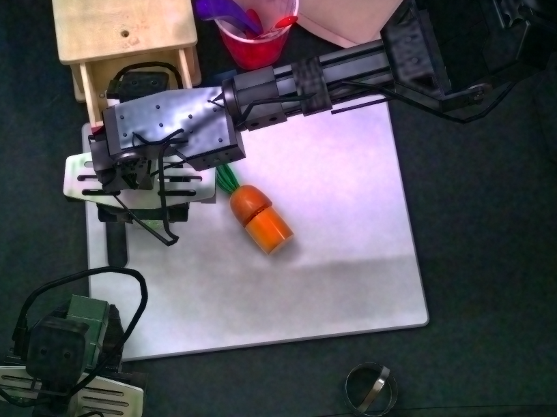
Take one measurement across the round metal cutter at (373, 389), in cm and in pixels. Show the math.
True size ≈ 5.8 cm
Edge pixels: (341, 389), (397, 389)
Size in the image = 397 - 341 = 56 px
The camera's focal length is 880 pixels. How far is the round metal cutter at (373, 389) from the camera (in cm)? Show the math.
Depth = focal length * true size / size in the image = 880 * 5.8 / 56 = 91.1 cm
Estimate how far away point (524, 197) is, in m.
1.020
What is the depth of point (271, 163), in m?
1.015
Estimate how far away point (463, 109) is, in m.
1.057
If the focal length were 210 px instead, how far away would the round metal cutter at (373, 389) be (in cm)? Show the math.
Depth = focal length * true size / size in the image = 210 * 5.8 / 56 = 21.8 cm
